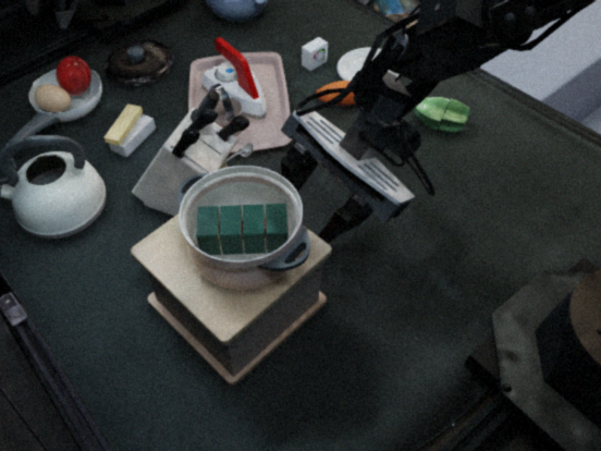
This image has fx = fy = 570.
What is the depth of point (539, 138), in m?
0.780
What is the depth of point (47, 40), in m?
1.019
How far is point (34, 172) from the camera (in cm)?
79.0
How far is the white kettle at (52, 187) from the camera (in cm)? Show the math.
Actual size ≈ 13.9 cm
Opposite edges: (8, 144), (90, 224)
Size in the image = √((90 − 8)² + (224 − 144)²) = 115 px
Depth = focal length × actual size / size in the image = 570 × 13.9 / 115 = 68.9 cm
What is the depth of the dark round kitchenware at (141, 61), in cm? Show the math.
Actual size ≈ 11.5 cm
Opposite edges: (105, 74), (171, 51)
Size in the image = √((171 − 105)² + (74 − 51)²) = 70 px
Depth = focal length × actual size / size in the image = 570 × 11.5 / 70 = 93.6 cm
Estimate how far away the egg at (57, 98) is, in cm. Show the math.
Actual size ≈ 5.4 cm
Opposite edges: (34, 98), (70, 98)
Size in the image = 70 − 34 = 36 px
Depth = focal length × actual size / size in the image = 570 × 5.4 / 36 = 85.5 cm
